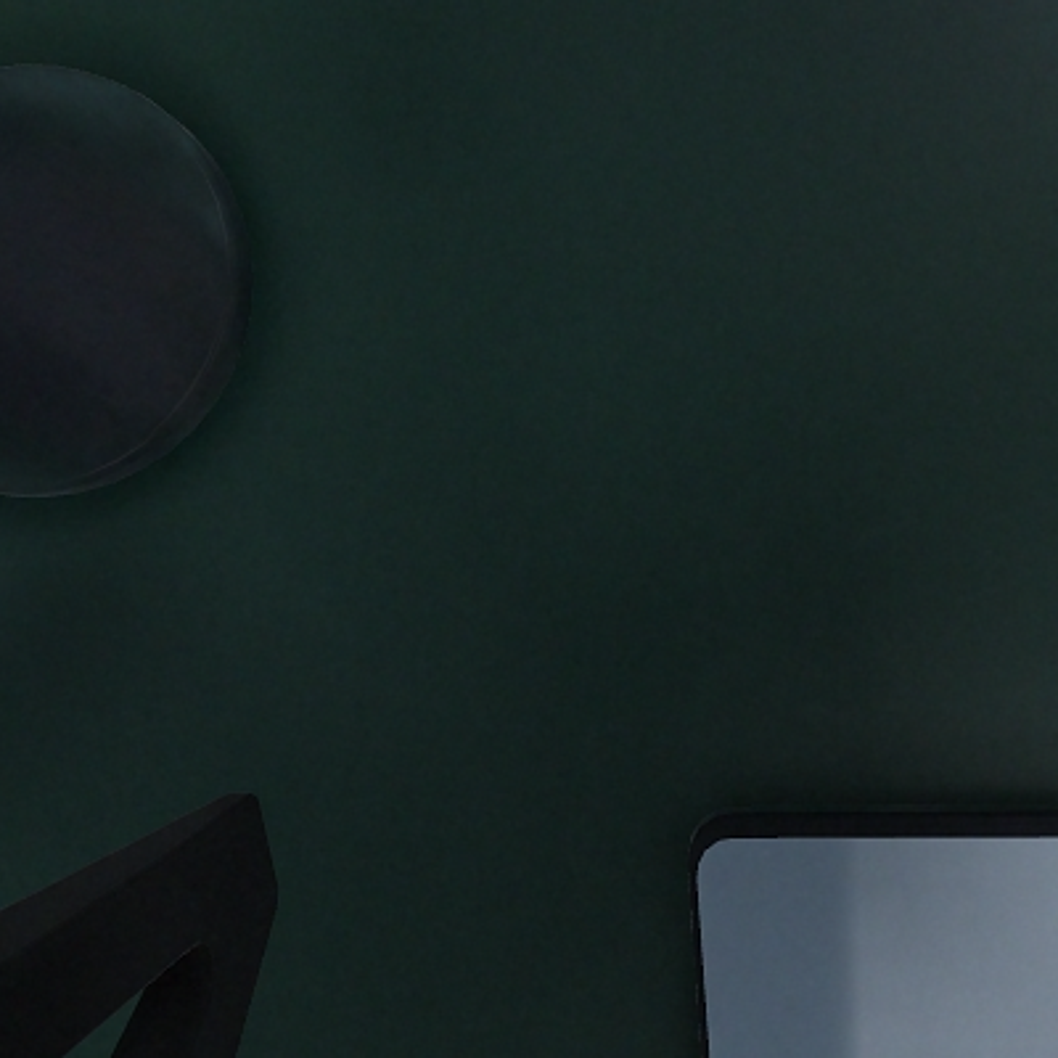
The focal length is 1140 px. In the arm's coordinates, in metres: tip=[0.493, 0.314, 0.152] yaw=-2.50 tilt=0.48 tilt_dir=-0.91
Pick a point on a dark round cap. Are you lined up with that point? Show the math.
Dark round cap: pixel (43, 279)
Where the gripper would land: (718, 738)
Error right in the picture ≈ -0.108 m
Error up in the picture ≈ 0.074 m
Picture right, in the arm's axes = (cos(yaw), sin(yaw)) = (cos(-2.50), sin(-2.50)) = (-0.801, -0.598)
Picture up, in the arm's axes = (-sin(yaw), cos(yaw)) = (0.598, -0.801)
Move = error right × picture right + error up × picture up = -0.108 × (-0.801, -0.598) + 0.074 × (0.598, -0.801) = (0.131, 0.005) m
Target = tip + move = (0.493, 0.314) + (0.131, 0.005) = (0.624, 0.319) m
Length of the move = √(0.131² + 0.005²) = 0.131 m
Lined up (within 0.02 m)? 0.131 ≥ 0.02, so no
